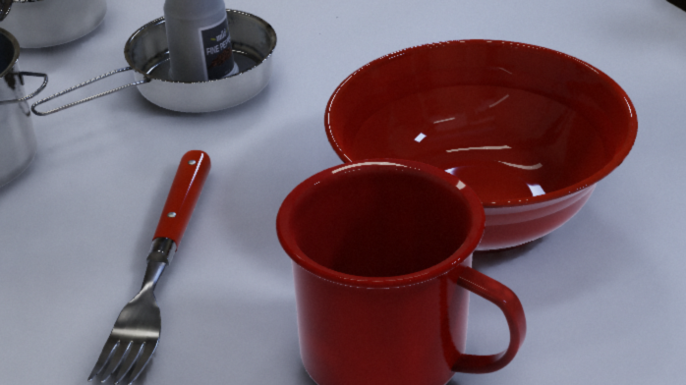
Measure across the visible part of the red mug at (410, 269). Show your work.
Actual span ≈ 8.8 cm
Endpoints: (296, 312), (478, 245)
Apparent span = √((478 - 296)² + (312 - 245)²) = 194 px
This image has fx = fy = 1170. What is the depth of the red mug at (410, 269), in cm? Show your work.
Depth = focal length × actual span / apparent span = 1170 × 8.8 / 194 = 53.1 cm
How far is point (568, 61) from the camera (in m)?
0.66
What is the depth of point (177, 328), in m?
0.59
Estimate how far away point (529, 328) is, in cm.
57.5
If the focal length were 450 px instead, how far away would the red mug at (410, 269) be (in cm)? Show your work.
Depth = focal length × actual span / apparent span = 450 × 8.8 / 194 = 20.4 cm
